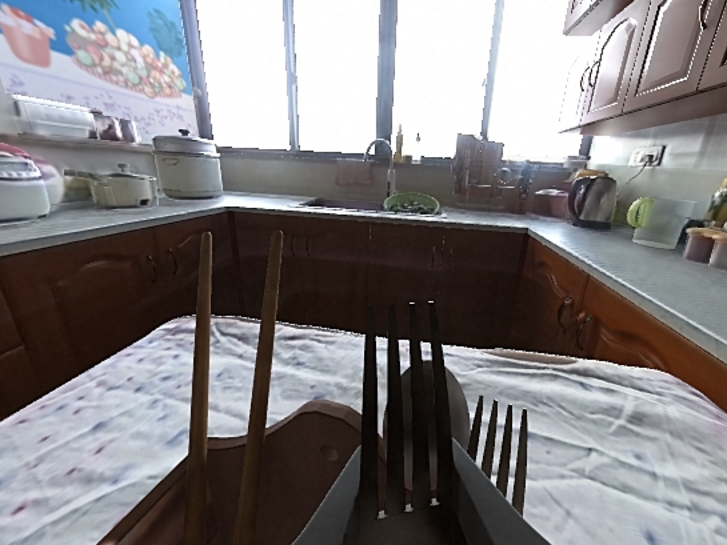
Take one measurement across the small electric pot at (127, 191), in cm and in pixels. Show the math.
True span: about 13.9 cm
Opposite edges: (111, 173), (111, 210)
Span in the image = 210 - 173 = 37 px
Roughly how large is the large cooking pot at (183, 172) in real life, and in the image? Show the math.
True span: about 36.5 cm
Opposite edges: (186, 129), (186, 201)
Span in the image = 201 - 129 = 72 px
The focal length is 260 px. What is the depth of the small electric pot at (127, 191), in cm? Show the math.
Depth = focal length * true span / span in the image = 260 * 13.9 / 37 = 97.7 cm
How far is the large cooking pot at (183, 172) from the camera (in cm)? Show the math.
Depth = focal length * true span / span in the image = 260 * 36.5 / 72 = 131.8 cm
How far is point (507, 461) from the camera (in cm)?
9.0
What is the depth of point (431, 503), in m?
0.059
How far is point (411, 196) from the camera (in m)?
1.567
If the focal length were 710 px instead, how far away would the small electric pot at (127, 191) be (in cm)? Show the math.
Depth = focal length * true span / span in the image = 710 * 13.9 / 37 = 266.7 cm
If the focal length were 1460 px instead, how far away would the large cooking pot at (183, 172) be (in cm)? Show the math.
Depth = focal length * true span / span in the image = 1460 * 36.5 / 72 = 740.1 cm
